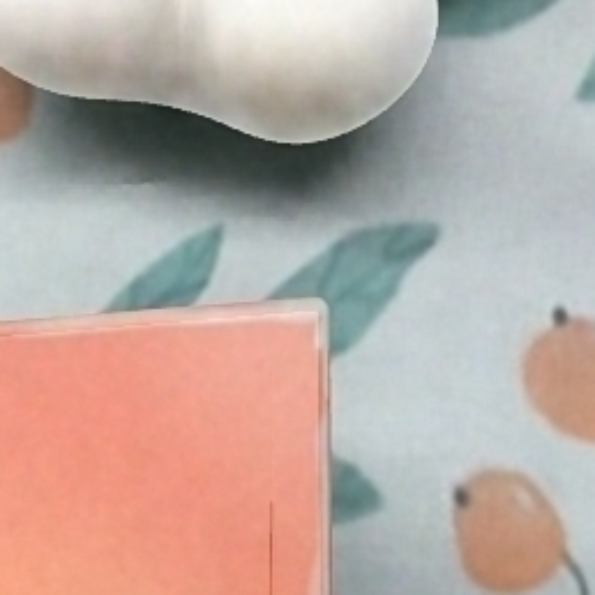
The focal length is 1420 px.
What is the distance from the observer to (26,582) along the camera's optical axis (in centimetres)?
15.8

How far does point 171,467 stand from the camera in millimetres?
164

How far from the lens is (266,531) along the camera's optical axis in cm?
16.3

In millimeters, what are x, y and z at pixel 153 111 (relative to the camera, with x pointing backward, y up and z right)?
(-265, 34, -27)

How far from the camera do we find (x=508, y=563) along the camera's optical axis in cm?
24.8

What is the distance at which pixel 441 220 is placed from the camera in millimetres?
264

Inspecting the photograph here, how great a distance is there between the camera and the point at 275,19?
0.709ft

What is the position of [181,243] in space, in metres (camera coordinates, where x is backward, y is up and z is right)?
(-0.259, 0.010, -0.021)

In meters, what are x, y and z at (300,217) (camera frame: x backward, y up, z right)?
(-0.262, 0.014, 0.000)

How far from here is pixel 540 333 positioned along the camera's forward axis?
260 mm

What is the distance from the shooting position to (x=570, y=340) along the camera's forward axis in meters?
0.260

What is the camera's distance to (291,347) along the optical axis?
0.557 ft
